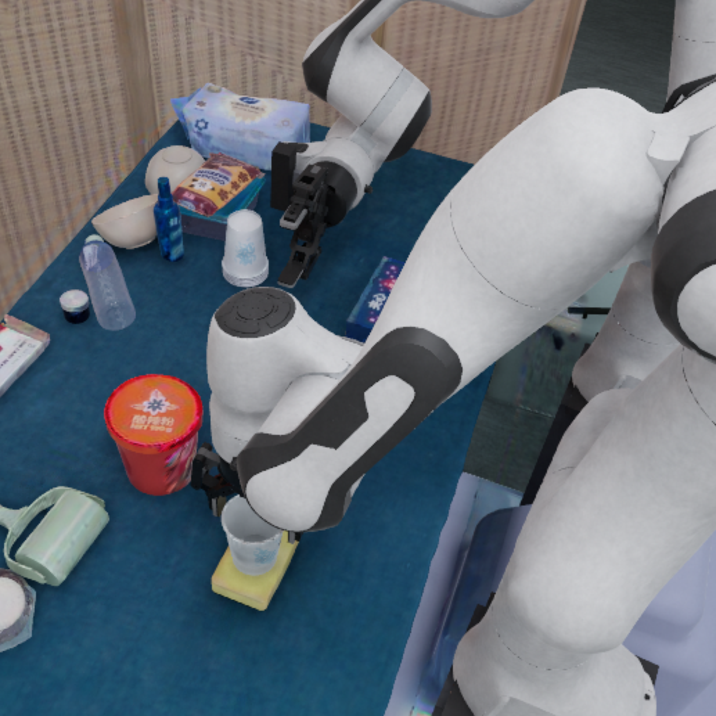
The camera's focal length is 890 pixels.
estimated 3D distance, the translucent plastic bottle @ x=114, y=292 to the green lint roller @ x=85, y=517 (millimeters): 379
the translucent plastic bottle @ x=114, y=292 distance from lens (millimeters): 1293
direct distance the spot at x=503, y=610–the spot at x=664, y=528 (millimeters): 259
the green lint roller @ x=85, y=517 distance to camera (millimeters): 1045
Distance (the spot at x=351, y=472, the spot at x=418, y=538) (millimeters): 479
